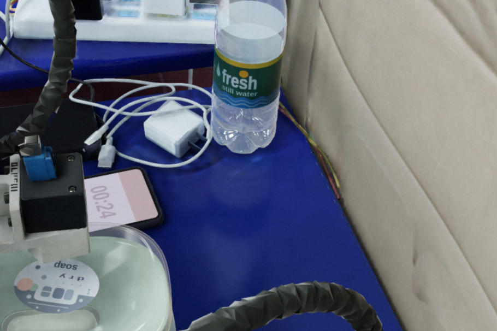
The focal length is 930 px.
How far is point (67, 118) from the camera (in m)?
0.869
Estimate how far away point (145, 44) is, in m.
0.998
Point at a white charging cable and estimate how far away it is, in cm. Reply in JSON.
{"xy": [104, 160], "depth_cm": 84.9}
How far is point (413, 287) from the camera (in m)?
0.744
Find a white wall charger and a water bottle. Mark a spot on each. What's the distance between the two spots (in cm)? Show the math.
White wall charger: at (190, 128), depth ≈ 86.6 cm
Water bottle: at (248, 129), depth ≈ 85.1 cm
Offset across the image ≈ 5.4 cm
Depth offset = 86.6 - 85.1 = 1.5 cm
Total distance = sqrt(offset across the image^2 + depth offset^2) = sqrt(5.4^2 + 1.5^2) = 5.6 cm
